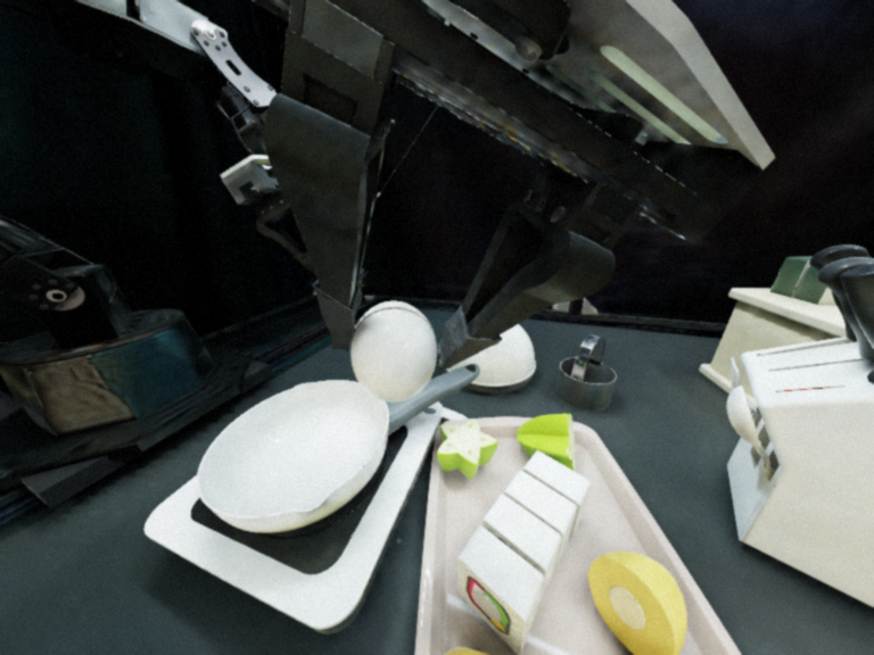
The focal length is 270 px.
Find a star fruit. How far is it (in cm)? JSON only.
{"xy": [471, 442], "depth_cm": 21.3}
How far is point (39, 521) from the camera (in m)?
0.20
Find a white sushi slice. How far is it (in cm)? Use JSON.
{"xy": [552, 506], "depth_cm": 16.0}
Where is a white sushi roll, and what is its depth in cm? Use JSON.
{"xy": [549, 471], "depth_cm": 18.2}
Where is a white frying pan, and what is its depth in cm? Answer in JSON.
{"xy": [295, 480], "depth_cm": 18.5}
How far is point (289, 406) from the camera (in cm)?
23.0
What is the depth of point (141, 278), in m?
0.41
